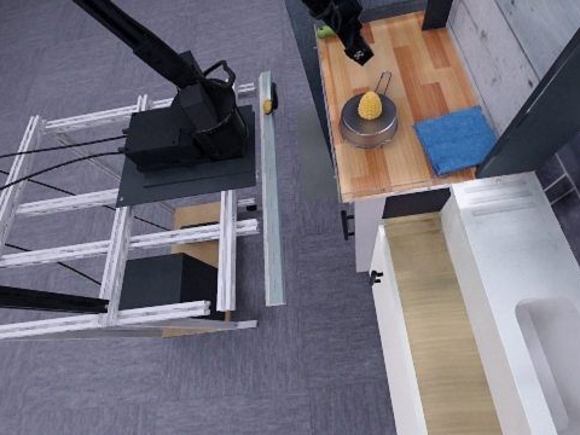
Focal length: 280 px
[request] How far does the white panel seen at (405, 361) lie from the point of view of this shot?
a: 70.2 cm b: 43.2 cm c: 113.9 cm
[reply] b
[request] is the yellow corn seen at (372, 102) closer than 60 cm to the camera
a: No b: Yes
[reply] b
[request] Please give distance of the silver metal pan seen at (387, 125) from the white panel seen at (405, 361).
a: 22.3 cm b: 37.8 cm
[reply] b
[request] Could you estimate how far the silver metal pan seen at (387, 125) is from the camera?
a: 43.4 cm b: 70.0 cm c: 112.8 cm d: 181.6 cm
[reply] a
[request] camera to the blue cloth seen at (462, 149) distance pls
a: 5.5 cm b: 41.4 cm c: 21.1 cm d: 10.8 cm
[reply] b
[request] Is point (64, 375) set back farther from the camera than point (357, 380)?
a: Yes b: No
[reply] a
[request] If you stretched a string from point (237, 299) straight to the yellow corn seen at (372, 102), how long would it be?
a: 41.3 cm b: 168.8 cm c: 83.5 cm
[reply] c
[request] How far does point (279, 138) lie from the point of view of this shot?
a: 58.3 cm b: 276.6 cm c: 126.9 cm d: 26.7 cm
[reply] c
